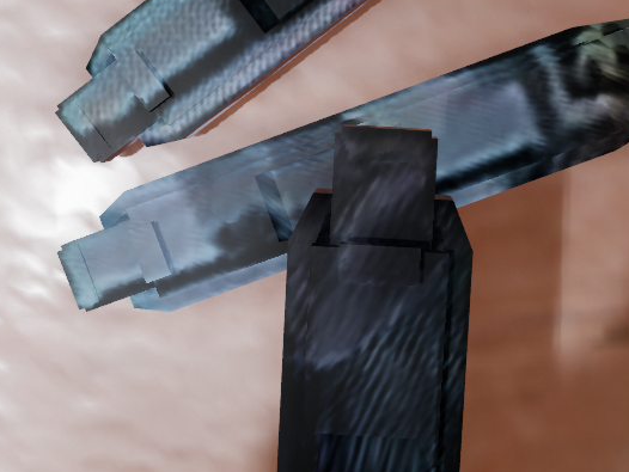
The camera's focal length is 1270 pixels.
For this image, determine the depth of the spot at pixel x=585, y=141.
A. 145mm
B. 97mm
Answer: A.
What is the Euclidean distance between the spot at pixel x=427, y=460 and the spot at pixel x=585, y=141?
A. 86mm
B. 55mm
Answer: B.
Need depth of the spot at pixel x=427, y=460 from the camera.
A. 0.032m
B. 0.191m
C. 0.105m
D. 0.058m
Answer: C.
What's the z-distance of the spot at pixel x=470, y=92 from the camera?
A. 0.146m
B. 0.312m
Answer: A.
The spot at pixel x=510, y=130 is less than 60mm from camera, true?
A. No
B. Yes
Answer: A.
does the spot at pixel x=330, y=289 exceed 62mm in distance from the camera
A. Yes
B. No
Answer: A.
